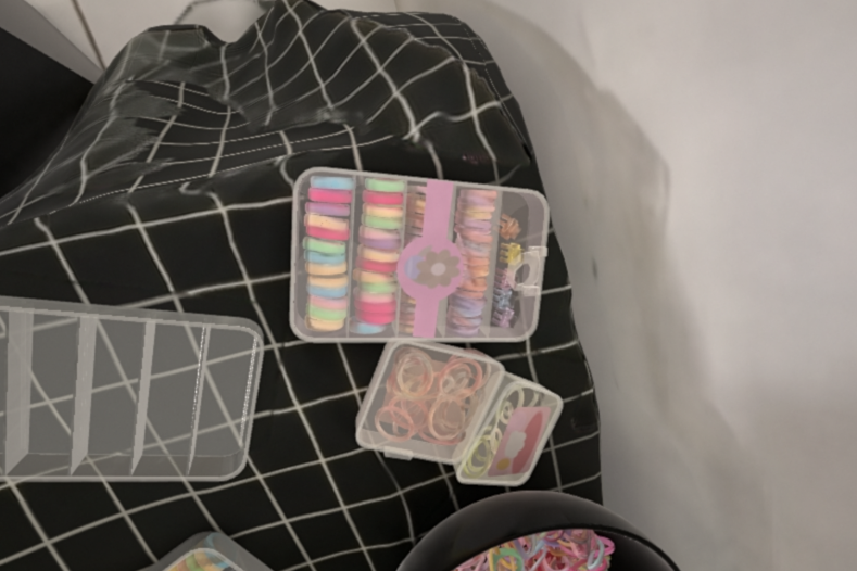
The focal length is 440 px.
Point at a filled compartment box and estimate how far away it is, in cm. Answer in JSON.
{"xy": [412, 240], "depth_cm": 20.4}
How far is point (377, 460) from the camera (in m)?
0.254
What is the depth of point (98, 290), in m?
0.194
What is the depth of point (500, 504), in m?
0.230
